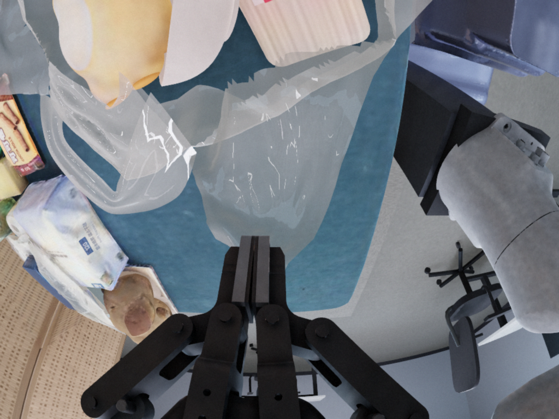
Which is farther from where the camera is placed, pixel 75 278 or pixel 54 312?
pixel 54 312

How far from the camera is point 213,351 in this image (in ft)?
0.262

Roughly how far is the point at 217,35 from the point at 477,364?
78.90 inches

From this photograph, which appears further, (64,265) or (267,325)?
(64,265)

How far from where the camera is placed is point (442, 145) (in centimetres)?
29.5

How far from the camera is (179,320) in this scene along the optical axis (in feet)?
0.288

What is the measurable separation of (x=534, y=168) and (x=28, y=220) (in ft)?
2.235

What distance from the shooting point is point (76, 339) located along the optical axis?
0.738 meters

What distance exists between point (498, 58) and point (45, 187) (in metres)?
0.720

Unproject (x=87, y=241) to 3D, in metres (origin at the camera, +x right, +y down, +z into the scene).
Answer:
(-0.314, 0.052, 0.346)

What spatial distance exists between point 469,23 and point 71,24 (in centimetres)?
44.1

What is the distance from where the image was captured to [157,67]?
0.157m

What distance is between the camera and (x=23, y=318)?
0.563m

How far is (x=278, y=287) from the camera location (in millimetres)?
106

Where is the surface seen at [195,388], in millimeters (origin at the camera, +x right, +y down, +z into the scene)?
(-26, 56, 65)

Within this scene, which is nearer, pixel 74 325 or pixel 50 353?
pixel 50 353

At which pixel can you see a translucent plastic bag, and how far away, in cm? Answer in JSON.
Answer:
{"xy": [298, 136], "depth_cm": 16.6}

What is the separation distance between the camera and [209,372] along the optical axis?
7.0 centimetres
